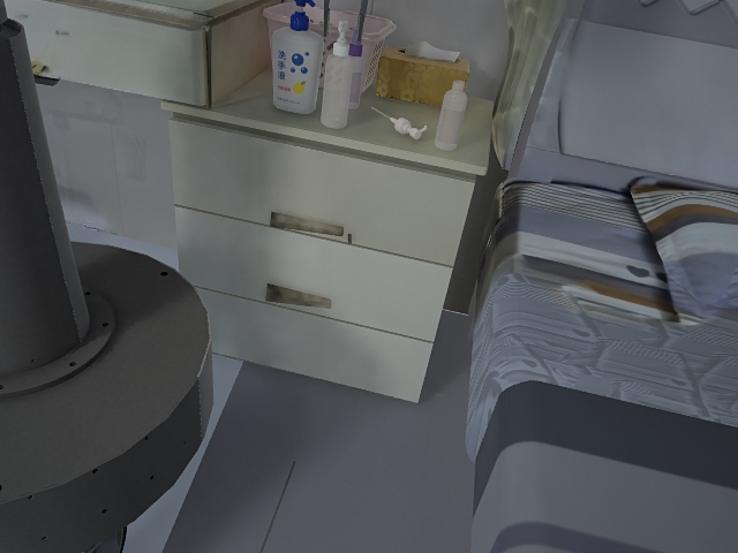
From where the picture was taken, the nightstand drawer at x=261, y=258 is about 1.134 metres away.
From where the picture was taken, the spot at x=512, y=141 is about 1.137 metres away.
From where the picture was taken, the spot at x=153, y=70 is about 0.956 metres away.
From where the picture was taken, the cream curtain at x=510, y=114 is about 1.109 metres away.
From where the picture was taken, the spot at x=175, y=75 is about 0.954 metres away.
